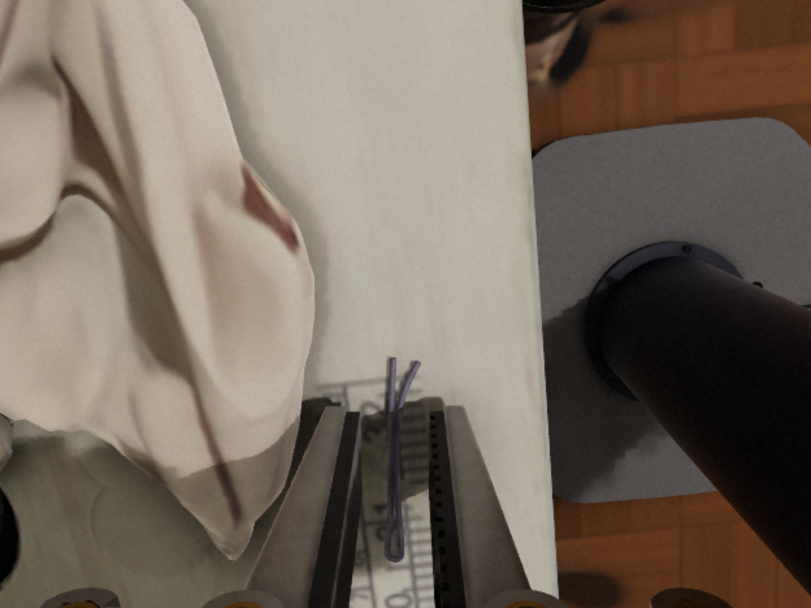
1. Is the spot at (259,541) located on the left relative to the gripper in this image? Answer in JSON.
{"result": true}
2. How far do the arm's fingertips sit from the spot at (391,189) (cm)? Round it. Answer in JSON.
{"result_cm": 6}
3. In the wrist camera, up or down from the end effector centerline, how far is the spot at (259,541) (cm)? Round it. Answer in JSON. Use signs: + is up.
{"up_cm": -3}
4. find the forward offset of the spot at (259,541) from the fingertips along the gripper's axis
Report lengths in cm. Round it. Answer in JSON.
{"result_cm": 1}
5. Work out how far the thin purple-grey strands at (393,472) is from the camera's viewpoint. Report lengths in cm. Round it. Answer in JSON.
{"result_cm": 17}
